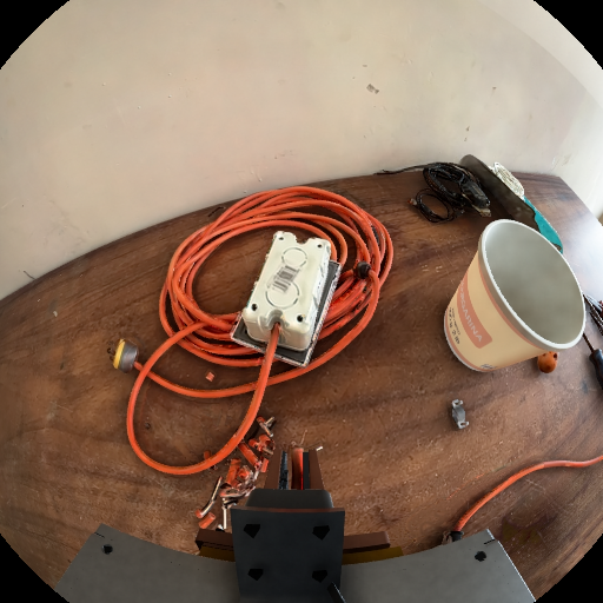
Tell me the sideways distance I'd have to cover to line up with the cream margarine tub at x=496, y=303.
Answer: 152 mm right
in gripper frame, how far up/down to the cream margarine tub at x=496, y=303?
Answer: 86 mm up
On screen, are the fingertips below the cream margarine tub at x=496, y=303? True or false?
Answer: True
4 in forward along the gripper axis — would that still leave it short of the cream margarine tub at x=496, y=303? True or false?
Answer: False
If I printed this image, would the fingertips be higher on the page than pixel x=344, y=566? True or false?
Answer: True
